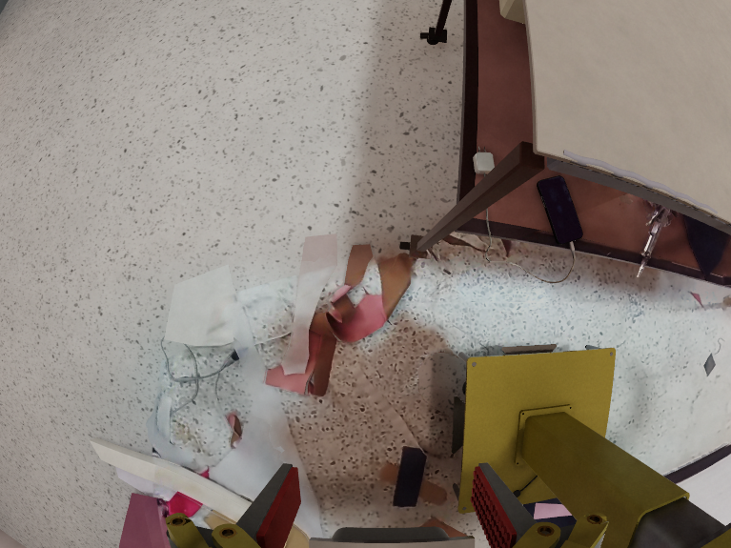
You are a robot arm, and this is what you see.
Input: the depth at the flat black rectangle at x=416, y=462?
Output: Roughly 114.1 centimetres.
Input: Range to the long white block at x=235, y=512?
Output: Roughly 108.8 centimetres.
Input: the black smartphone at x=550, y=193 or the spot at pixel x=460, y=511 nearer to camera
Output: The black smartphone at x=550, y=193.
